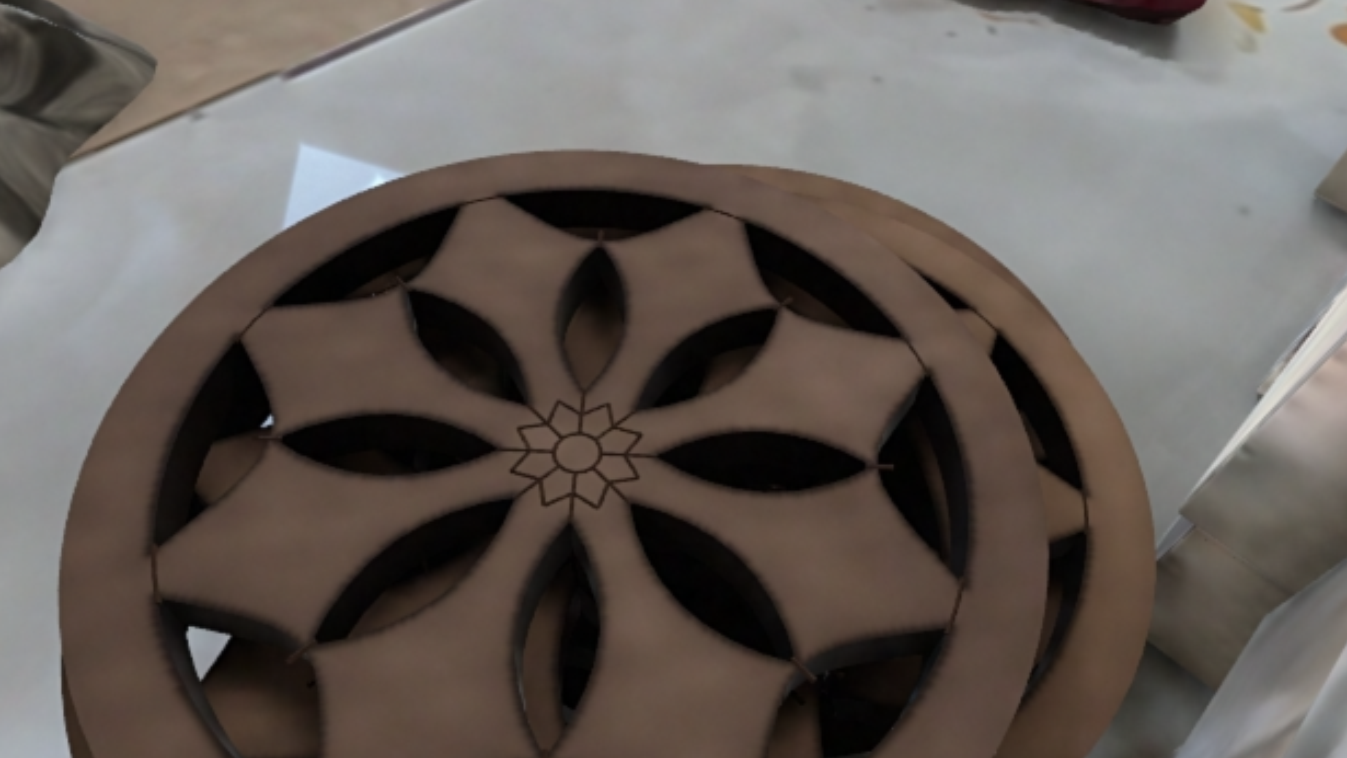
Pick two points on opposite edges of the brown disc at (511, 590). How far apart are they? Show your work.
Actual size ≈ 13.0 cm
Edge pixels: (72, 700), (1035, 460)
Size in pixels = √((1035 - 72)² + (700 - 460)²) = 992 px
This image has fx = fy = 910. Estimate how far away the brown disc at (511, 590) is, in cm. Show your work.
Distance from the camera = focal length · actual size / size in pixels = 910 · 13.0 / 992 = 11.9 cm
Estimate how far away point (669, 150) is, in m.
0.273
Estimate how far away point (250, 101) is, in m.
0.274
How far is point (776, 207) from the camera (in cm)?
16.5
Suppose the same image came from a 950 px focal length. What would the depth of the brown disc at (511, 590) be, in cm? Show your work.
Distance from the camera = focal length · actual size / size in pixels = 950 · 13.0 / 992 = 12.4 cm
